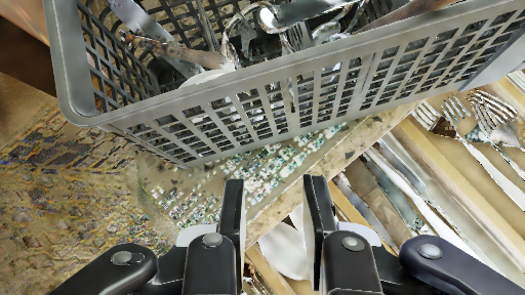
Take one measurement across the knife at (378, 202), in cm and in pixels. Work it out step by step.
Physical size ~ 1.9 cm
Edges: (371, 208), (387, 196)
Size in pixels = sqrt((387 - 371)**2 + (208 - 196)**2) = 20 px
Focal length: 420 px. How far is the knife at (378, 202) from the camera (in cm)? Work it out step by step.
Depth = focal length * physical size / size in pixels = 420 * 1.9 / 20 = 39.9 cm
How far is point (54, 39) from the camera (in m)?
0.189
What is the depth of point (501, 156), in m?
0.403
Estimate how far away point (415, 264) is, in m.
0.098
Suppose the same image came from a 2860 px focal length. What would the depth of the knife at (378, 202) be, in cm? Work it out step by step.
Depth = focal length * physical size / size in pixels = 2860 * 1.9 / 20 = 271.7 cm
